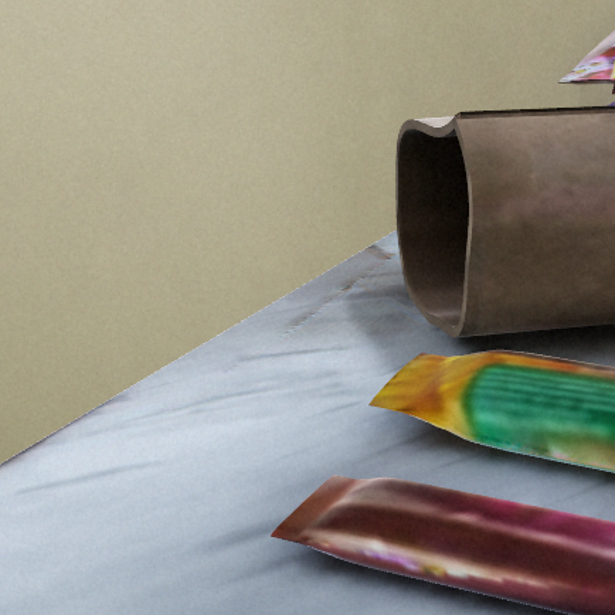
Tell me which of the brown cardboard tube near (602,244) and the spot at (468,369) sits nearer to the lens. Answer: The spot at (468,369).
Order the spot at (471,530) and the spot at (605,254) by distance to the camera: which is closest? Answer: The spot at (471,530).
Depth to the spot at (438,374), please. Answer: 25.8 cm.
Find the distance between the spot at (493,160) and the camera. Answer: 28.8 cm.
